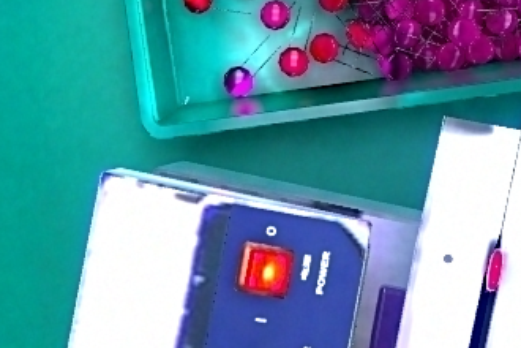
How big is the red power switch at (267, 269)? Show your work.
True size: about 1.8 cm
Endpoints: (264, 290), (271, 251)
Size in pixels = sqrt((271 - 264)^2 + (290 - 251)^2) = 40 px
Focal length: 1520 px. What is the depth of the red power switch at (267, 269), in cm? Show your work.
Distance from the camera = focal length * true size / size in pixels = 1520 * 1.8 / 40 = 68.4 cm
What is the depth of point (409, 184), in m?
0.979
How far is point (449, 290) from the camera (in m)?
0.717
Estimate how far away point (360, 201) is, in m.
0.927
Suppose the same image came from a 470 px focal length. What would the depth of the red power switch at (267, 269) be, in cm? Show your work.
Distance from the camera = focal length * true size / size in pixels = 470 * 1.8 / 40 = 21.1 cm
